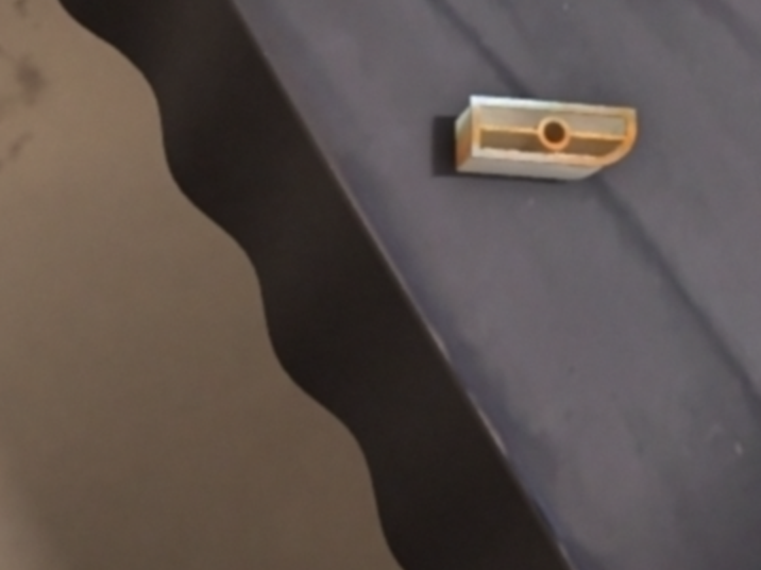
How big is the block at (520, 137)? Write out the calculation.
Actual size ≈ 5.7 cm
Opposite edges: (457, 132), (630, 146)
Size in the image = √((630 - 457)² + (146 - 132)²) = 174 px
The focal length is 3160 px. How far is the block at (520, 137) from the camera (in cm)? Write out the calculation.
Depth = focal length · actual size / size in the image = 3160 · 5.7 / 174 = 103.5 cm
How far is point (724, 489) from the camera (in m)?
1.035
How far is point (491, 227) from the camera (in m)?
1.051
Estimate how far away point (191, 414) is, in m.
1.413
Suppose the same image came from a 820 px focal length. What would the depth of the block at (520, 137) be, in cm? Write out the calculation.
Depth = focal length · actual size / size in the image = 820 · 5.7 / 174 = 26.9 cm
